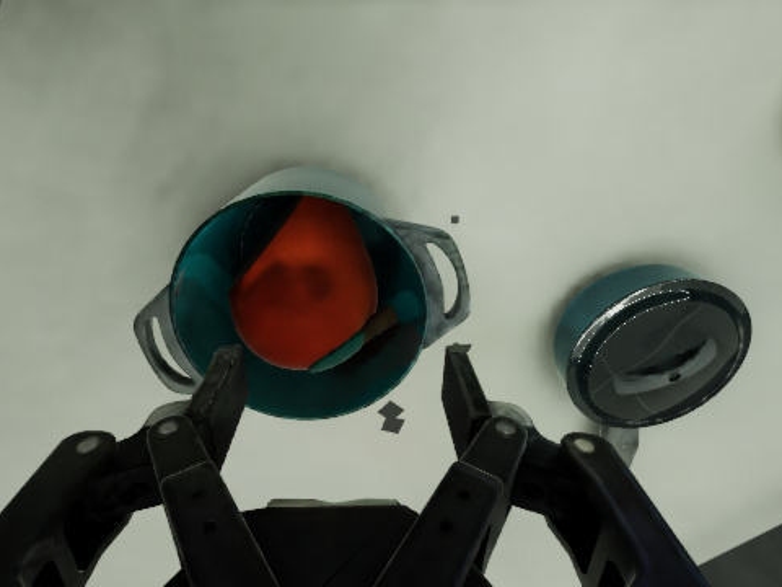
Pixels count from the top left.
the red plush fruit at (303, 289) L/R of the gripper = left
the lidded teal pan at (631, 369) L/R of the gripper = right
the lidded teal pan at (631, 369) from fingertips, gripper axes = 17 cm to the right, 6 cm down, 8 cm forward
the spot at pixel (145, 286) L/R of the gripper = left
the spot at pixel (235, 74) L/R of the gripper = left
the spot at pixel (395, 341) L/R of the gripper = right
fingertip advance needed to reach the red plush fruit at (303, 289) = 3 cm
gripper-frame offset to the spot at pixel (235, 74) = 6 cm to the left, 10 cm up, 10 cm forward
